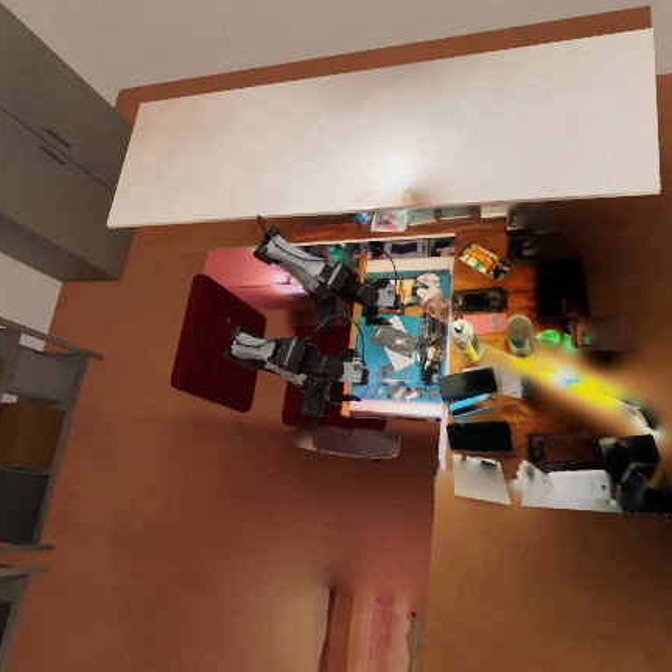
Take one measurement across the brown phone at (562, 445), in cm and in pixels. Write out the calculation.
True size ≈ 16.2 cm
Endpoints: (530, 450), (591, 442)
Apparent size = √((591 − 530)² + (450 − 442)²) = 62 px
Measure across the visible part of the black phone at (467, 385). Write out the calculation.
True size ≈ 16.7 cm
Endpoints: (440, 390), (496, 380)
Apparent size = √((496 − 440)² + (390 − 380)²) = 57 px
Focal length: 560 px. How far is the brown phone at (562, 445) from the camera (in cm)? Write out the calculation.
Distance = focal length × true size ÷ apparent size = 560 × 16.2 ÷ 62 = 146.3 cm
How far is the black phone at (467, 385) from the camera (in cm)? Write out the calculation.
Distance = focal length × true size ÷ apparent size = 560 × 16.7 ÷ 57 = 164.1 cm
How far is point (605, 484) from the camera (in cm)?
148.1
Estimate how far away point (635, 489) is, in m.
1.442
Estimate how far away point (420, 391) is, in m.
1.814
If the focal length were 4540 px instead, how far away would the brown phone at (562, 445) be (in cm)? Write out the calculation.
Distance = focal length × true size ÷ apparent size = 4540 × 16.2 ÷ 62 = 1186.3 cm
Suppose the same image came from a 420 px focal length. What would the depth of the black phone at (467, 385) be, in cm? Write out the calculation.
Distance = focal length × true size ÷ apparent size = 420 × 16.7 ÷ 57 = 123.1 cm
